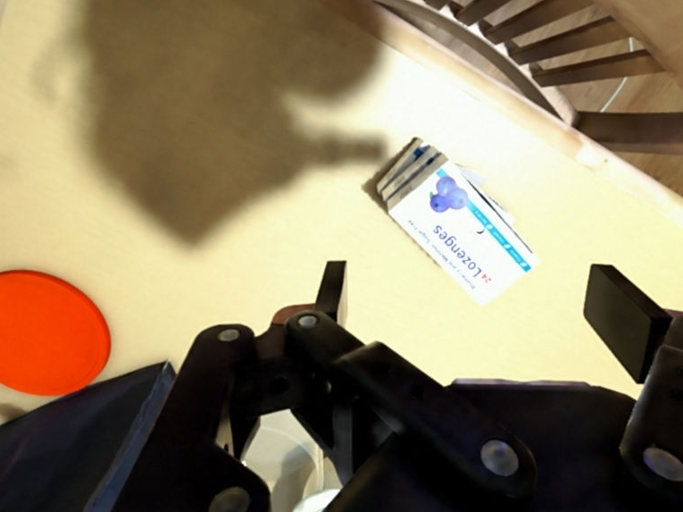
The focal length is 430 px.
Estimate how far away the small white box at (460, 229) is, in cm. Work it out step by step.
Physical size ≈ 12.3 cm
Edge pixels: (413, 179), (512, 283)
Size in the image = √((512 − 413)² + (283 − 179)²) = 144 px
Depth = focal length × physical size ÷ size in the image = 430 × 12.3 ÷ 144 = 36.7 cm
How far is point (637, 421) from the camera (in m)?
0.07
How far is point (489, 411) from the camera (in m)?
0.09
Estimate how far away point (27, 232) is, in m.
0.45
